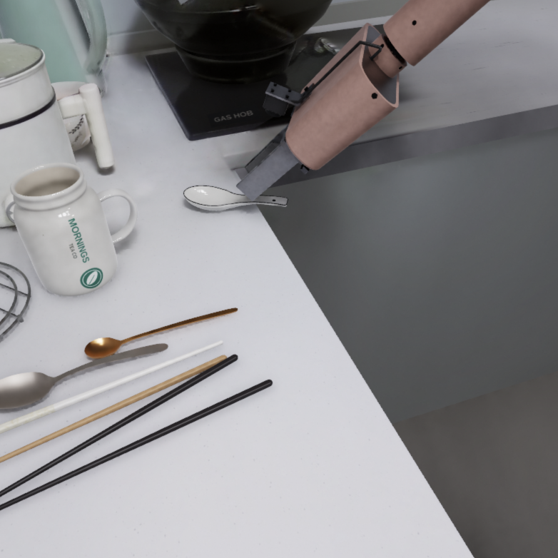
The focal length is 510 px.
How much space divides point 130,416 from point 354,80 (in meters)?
0.333

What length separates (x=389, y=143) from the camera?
0.774 m

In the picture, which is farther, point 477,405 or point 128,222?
point 477,405

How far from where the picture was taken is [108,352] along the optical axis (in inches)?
17.62

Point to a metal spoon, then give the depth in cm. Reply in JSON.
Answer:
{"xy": [33, 388], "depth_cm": 41.8}

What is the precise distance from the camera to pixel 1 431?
1.264ft

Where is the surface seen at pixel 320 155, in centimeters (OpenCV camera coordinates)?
(3.8, -11.5, 48.8)

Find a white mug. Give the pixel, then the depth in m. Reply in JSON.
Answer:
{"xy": [77, 232], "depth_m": 0.468}

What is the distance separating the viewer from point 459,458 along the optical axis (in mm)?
1262

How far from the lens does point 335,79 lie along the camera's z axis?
1.550 feet

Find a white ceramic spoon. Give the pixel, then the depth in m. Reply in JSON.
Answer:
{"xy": [205, 198], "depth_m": 0.642}

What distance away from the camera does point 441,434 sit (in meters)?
1.315

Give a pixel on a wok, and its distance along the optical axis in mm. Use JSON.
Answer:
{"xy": [267, 1], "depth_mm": 865}

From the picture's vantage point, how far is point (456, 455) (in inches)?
49.91

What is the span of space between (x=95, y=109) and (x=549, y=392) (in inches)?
52.79

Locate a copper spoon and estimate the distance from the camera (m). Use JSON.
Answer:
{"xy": [97, 350], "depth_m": 0.449}

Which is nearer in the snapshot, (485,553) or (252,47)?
(252,47)

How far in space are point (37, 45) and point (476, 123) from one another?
0.705 m

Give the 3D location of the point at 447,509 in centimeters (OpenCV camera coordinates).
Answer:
(38.2, 52.7, 116.2)

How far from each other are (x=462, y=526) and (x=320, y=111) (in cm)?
103.5

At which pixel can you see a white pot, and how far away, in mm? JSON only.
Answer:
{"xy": [33, 88], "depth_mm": 553}

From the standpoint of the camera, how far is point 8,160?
560 millimetres

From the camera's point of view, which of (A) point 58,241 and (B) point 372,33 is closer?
(A) point 58,241
